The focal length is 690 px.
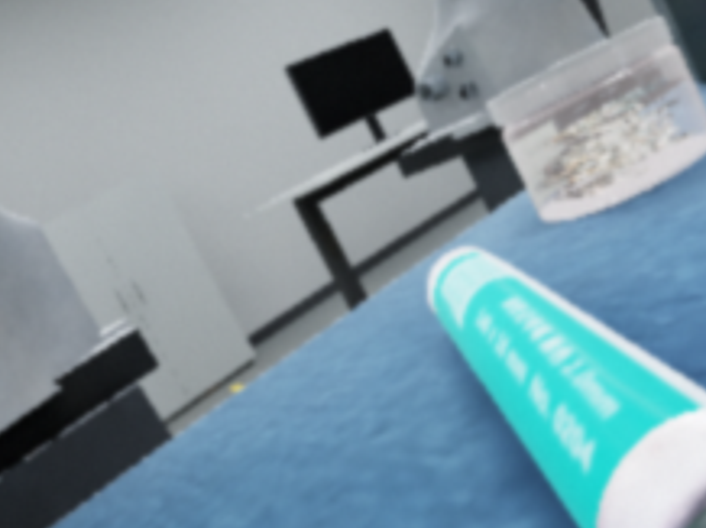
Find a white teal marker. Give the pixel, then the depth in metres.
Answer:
(671, 455), 0.041 metres

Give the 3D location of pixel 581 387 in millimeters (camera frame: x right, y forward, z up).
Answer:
(20, 57, -11)

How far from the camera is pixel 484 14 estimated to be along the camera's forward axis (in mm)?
518

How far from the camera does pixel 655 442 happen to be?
4.3 cm

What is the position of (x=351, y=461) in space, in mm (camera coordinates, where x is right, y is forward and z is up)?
(-1, 108, -32)

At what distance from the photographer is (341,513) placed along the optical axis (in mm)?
93

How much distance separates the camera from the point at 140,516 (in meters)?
0.133

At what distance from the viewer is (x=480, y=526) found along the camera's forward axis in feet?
0.241

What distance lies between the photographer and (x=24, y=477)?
28.0cm

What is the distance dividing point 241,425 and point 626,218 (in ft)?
0.343

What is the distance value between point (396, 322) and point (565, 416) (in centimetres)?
11.8

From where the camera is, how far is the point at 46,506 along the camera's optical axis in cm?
28.3

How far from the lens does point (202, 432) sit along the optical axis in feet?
0.555
